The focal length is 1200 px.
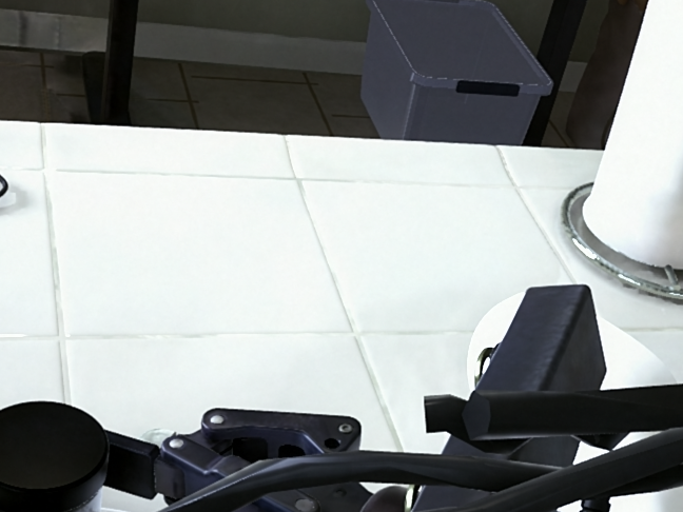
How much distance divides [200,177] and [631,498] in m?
0.358

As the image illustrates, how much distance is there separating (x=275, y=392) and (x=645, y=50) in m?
0.305

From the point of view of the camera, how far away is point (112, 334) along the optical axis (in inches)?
24.27

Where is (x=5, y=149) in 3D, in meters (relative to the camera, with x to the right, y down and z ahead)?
(-0.199, -0.064, 0.735)

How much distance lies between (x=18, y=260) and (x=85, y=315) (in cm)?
5.6

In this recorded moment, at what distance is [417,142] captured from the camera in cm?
82.9

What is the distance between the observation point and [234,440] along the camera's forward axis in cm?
46.0

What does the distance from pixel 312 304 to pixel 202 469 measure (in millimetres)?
249

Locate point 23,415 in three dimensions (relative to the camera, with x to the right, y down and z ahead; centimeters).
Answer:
(-11.0, 5.6, 42.8)

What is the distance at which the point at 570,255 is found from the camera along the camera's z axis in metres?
0.757

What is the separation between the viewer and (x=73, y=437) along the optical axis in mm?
423

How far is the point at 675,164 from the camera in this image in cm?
71.0

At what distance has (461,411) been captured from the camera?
0.209 metres

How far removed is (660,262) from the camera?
74.8 centimetres

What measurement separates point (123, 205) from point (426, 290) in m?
0.182

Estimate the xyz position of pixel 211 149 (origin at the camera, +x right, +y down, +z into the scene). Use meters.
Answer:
(-0.082, -0.068, 0.775)

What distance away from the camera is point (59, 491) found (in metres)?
0.403

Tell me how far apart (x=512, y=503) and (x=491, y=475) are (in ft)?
0.038
